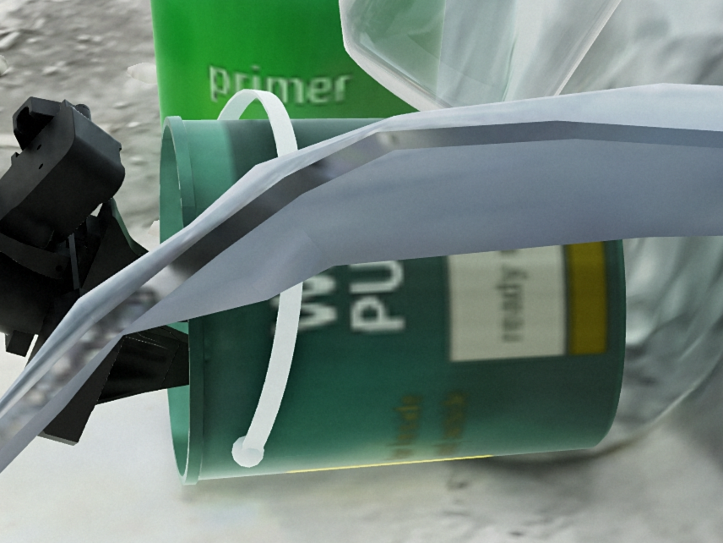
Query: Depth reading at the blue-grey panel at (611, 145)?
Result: 90 centimeters
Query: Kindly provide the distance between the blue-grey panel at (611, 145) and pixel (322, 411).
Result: 39 centimeters
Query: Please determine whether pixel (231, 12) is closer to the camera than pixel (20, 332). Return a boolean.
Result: false
